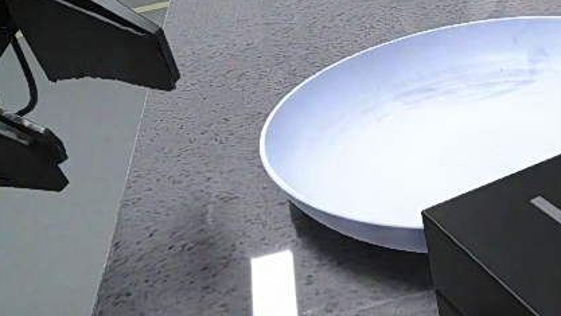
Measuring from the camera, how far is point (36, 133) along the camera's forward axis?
0.254m

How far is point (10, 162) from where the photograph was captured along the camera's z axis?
0.272 metres

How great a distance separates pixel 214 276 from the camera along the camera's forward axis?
36.5 cm

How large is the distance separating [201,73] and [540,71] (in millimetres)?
247

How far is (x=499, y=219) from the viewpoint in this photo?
239 mm

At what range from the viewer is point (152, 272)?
380 millimetres

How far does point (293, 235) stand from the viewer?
0.378 m

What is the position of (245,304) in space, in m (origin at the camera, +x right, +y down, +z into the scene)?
(-0.014, 0.061, 0.340)

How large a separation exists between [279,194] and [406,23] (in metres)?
0.235

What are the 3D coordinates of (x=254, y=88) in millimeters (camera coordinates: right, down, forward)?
(-15, -45, 550)

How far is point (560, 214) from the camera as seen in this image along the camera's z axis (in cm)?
23.4

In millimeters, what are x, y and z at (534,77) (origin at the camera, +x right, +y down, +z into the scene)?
(146, -47, 452)

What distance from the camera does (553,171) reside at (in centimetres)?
25.6

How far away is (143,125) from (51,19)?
0.717ft

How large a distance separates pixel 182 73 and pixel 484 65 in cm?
23.0

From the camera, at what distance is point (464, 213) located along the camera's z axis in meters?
0.247
